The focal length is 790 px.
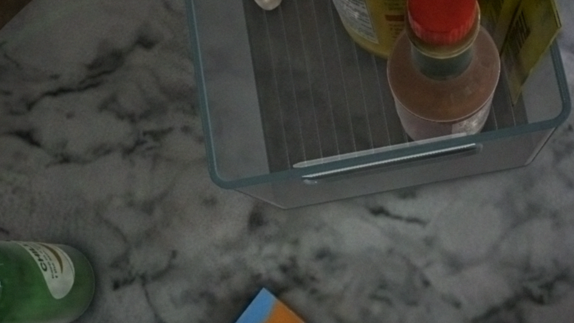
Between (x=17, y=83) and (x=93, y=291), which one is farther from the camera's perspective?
(x=17, y=83)

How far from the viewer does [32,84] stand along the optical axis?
1.638 feet

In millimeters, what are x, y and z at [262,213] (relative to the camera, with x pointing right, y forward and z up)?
(-14, 458, -30)

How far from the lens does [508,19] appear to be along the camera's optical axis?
0.359 meters

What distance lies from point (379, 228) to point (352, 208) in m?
0.019

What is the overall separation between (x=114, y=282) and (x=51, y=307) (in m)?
0.054

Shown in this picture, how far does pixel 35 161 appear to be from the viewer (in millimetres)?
492

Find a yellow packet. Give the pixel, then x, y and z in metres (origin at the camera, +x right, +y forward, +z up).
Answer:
(537,7), at (0.097, 0.307, 0.060)

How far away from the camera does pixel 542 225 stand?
0.427 meters

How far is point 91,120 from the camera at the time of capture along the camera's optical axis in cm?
48.8

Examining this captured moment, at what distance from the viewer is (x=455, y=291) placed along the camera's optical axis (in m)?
0.431

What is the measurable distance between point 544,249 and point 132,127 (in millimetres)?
250

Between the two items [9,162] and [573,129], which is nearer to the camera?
[573,129]

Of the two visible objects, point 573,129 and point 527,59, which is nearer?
point 527,59

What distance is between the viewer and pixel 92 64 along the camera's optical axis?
0.493 m

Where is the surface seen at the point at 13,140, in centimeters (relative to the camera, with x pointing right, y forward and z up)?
(-17.4, 49.7, 1.3)

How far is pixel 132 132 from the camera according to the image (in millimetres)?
481

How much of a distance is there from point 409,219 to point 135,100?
18.2cm
